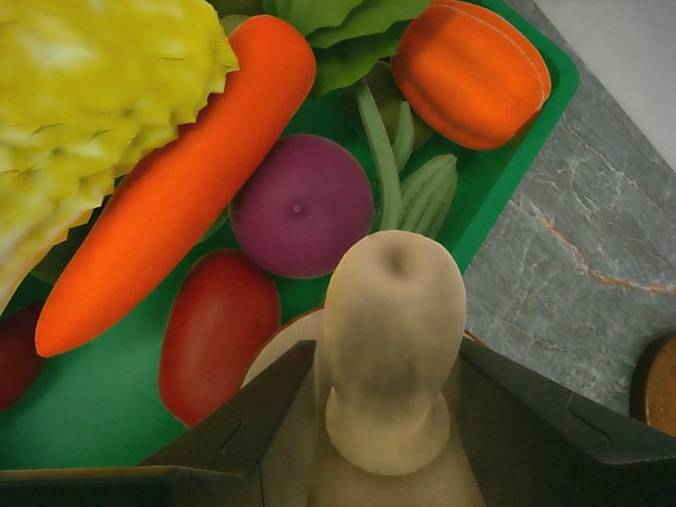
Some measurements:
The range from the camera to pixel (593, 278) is 0.297 m.
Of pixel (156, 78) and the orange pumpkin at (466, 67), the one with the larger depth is the orange pumpkin at (466, 67).
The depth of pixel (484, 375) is 0.082 m.
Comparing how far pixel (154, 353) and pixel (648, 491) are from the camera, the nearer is pixel (648, 491).
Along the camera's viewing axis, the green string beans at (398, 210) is 0.201 m out.
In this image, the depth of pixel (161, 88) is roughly 0.143 m.
